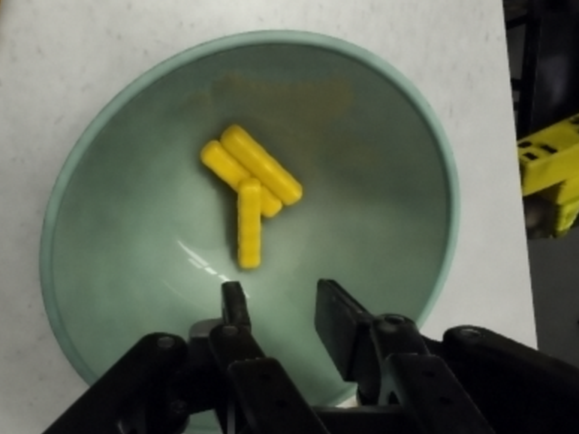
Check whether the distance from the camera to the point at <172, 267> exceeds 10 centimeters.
yep
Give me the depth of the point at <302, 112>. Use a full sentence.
In camera coordinates, the point at <302, 112> has a depth of 21.4 centimeters.
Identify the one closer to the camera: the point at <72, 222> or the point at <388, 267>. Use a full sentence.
Of the point at <72, 222> and the point at <388, 267>, the camera is closer to the point at <72, 222>.
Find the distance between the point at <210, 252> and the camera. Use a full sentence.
The camera is separated from the point at <210, 252> by 24.8 centimeters.
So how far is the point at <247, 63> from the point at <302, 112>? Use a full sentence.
In the real scene, the point at <247, 63> and the point at <302, 112> are separated by 5.1 centimeters, point to point.
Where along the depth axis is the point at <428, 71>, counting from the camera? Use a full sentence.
The estimated depth of the point at <428, 71> from the camera is 27.8 centimeters.
